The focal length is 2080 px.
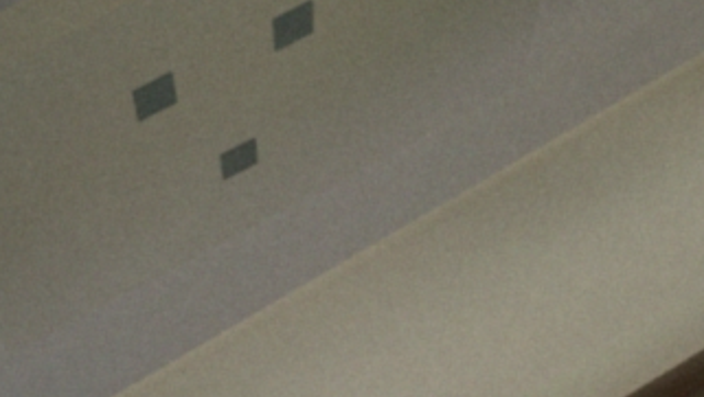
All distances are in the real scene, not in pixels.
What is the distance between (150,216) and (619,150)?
3.03 inches

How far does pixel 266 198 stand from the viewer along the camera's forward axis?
0.890ft

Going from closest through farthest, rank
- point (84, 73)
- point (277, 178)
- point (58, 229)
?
point (84, 73) → point (58, 229) → point (277, 178)

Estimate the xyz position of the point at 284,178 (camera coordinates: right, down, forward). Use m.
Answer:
(-0.009, -0.003, 0.268)

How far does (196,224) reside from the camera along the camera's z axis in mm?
266

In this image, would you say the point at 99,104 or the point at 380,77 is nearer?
the point at 99,104

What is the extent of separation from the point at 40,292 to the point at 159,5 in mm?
64

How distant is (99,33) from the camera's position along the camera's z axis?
20.3 cm

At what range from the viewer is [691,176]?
19.4cm

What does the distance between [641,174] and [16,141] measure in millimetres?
65

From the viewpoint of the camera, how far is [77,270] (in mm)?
258

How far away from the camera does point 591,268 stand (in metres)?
0.191

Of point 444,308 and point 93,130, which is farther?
point 93,130

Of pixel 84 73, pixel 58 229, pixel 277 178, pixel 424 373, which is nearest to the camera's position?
pixel 424 373

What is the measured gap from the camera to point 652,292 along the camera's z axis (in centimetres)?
19.2

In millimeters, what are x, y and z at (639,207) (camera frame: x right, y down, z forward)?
(26, 1, 192)

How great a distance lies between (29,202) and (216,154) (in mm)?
27

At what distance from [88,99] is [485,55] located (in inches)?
2.73

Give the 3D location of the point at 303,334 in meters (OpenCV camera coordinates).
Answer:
(-0.004, 0.012, 0.190)

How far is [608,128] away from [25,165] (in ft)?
0.208

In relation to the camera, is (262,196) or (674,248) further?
(262,196)

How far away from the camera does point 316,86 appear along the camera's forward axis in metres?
0.246

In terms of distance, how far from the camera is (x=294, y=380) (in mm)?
187
